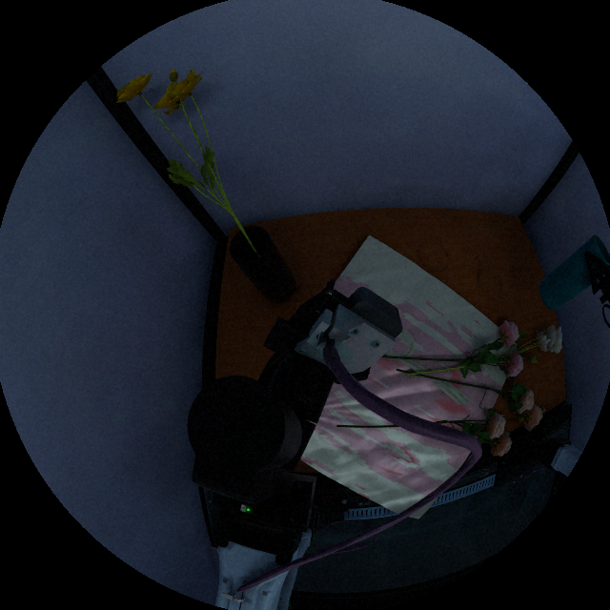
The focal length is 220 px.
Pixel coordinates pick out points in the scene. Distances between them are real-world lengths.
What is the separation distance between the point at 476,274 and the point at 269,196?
0.638 meters

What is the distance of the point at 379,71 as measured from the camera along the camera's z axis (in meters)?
0.219

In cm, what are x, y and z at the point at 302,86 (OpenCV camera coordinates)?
(-0.5, -42.1, 26.4)

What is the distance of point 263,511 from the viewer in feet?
0.359

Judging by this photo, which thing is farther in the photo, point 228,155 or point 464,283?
point 464,283

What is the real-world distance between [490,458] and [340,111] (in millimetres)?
903

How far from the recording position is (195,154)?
0.395 metres

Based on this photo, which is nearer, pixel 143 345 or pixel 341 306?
pixel 341 306

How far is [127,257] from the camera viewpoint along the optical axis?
1.093ft

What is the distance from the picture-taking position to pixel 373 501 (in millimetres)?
342

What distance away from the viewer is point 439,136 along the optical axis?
1.110 feet

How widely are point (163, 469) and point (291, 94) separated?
85.0cm

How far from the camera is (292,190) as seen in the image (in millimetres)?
550

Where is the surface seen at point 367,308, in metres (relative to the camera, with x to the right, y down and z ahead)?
(0.042, 0.002, 0.141)

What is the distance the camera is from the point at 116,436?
240mm

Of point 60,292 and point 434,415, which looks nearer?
point 60,292

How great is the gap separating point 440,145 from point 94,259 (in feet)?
2.597
